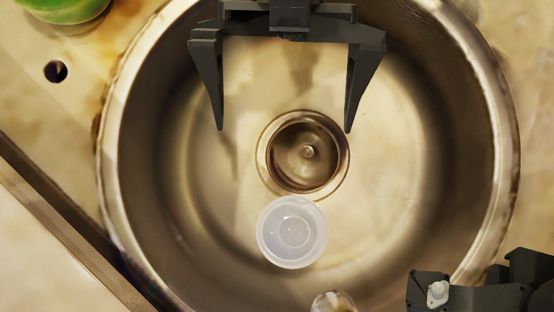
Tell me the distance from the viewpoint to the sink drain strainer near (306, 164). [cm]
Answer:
Roughly 73.1 cm
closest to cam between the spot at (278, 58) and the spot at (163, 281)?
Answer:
The spot at (163, 281)
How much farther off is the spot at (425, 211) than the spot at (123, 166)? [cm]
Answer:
Roughly 12.4 cm
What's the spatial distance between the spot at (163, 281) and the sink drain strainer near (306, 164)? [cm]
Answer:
Roughly 23.4 cm
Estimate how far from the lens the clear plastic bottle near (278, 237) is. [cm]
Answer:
Roughly 53.1 cm
